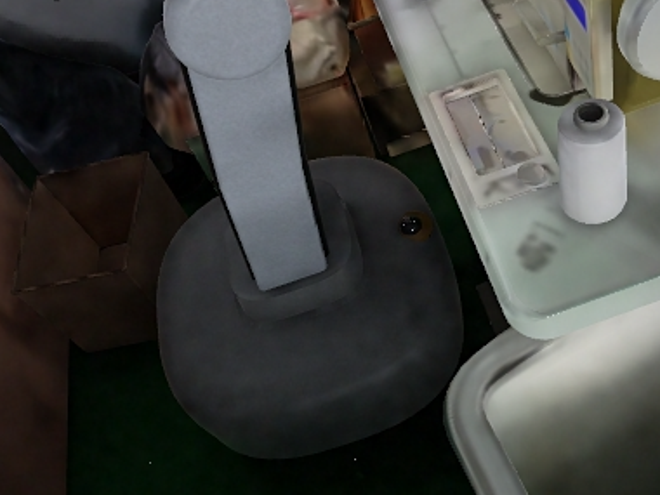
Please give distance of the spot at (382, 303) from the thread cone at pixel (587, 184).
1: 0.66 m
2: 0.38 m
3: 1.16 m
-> 1
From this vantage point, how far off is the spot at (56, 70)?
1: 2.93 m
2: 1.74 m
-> 2
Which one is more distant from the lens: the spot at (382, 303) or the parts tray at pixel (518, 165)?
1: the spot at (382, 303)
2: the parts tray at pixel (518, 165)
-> 1
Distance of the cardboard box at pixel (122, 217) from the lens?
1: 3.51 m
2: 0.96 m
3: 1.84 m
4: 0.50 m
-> 3
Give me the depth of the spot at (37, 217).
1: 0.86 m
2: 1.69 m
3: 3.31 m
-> 2
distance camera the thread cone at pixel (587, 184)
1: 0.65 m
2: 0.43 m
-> 1
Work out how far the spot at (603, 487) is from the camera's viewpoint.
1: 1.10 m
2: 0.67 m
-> 1
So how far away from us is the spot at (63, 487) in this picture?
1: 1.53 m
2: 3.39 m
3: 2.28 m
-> 1
